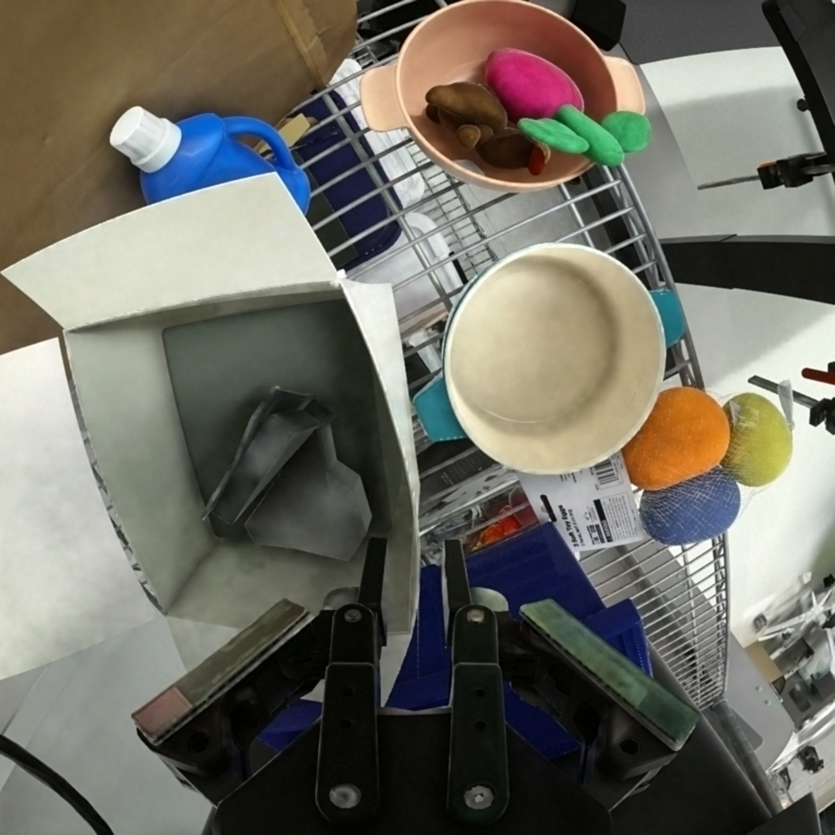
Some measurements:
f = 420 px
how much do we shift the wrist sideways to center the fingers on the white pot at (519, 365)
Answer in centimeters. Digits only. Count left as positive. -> -6.6
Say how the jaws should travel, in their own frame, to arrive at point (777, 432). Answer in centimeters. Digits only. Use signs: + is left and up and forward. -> [-25.7, 1.9, 7.8]
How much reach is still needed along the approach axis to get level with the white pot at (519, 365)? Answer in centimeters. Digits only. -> 13.1
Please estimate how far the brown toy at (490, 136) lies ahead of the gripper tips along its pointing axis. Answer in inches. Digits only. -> 3.4
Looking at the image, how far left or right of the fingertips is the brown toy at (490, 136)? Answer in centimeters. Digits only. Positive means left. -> -3.8
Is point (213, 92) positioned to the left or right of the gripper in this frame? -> left
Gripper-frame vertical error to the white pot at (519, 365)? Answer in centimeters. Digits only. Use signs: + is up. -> 4.7
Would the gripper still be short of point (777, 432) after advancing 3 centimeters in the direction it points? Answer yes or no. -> yes
